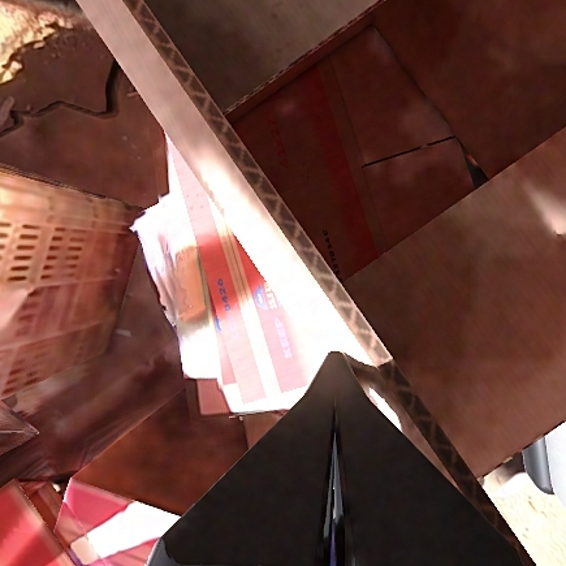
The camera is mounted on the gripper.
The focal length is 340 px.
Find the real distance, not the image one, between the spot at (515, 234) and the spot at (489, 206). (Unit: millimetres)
23 mm.
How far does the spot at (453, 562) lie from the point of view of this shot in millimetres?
38 mm.
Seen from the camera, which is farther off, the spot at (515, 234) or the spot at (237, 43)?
The spot at (237, 43).
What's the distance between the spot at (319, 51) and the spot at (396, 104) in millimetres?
129 mm.
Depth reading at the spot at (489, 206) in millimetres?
184 mm.
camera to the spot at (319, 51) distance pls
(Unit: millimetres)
432 mm.
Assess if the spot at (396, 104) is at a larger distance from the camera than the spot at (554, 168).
Yes.
